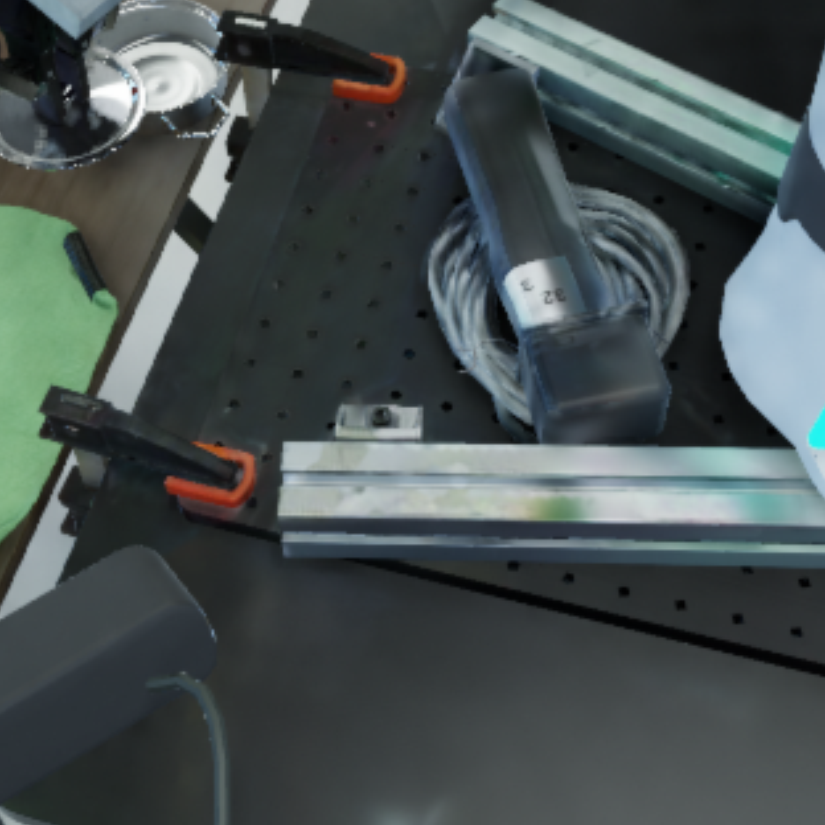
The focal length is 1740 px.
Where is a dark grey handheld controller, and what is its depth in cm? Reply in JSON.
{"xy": [604, 371], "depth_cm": 77.7}
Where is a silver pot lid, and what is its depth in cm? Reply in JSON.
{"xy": [40, 144], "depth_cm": 99.8}
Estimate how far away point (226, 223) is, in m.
0.94
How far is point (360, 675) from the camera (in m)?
0.78
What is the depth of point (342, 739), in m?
0.77
